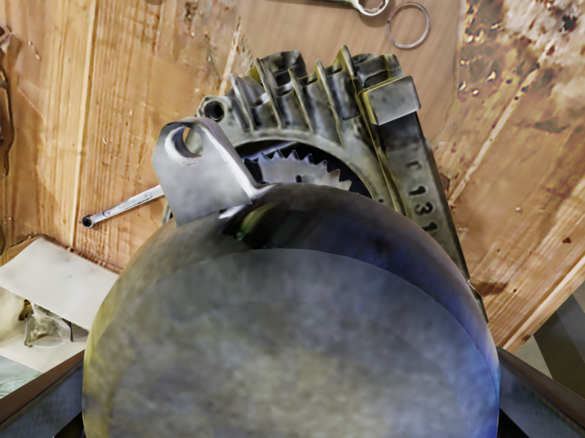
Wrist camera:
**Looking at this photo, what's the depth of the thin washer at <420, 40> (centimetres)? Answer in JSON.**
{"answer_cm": 23.5}

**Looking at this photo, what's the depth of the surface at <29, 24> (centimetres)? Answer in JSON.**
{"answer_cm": 28.2}

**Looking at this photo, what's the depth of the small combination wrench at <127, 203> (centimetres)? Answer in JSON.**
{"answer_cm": 32.8}

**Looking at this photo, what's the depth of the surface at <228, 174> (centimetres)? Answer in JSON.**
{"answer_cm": 7.5}

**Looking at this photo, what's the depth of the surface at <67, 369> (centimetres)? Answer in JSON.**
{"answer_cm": 8.3}

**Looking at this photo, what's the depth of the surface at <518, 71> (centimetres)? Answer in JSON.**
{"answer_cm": 23.4}

